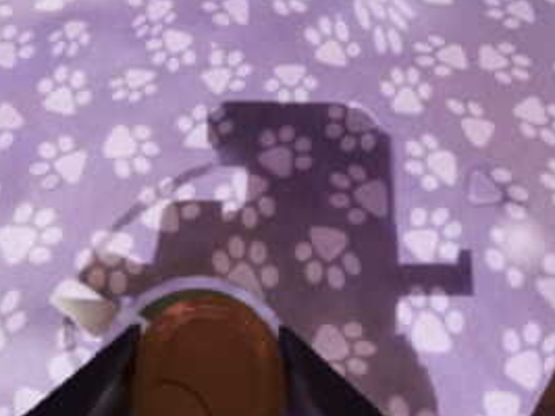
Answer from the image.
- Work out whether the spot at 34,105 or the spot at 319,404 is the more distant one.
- the spot at 34,105
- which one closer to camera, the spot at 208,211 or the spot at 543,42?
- the spot at 208,211
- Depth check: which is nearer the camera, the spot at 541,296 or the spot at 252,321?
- the spot at 252,321
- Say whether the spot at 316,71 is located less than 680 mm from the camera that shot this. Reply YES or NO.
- YES
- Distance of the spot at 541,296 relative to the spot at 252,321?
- 244 mm
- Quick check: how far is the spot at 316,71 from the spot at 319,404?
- 286 mm
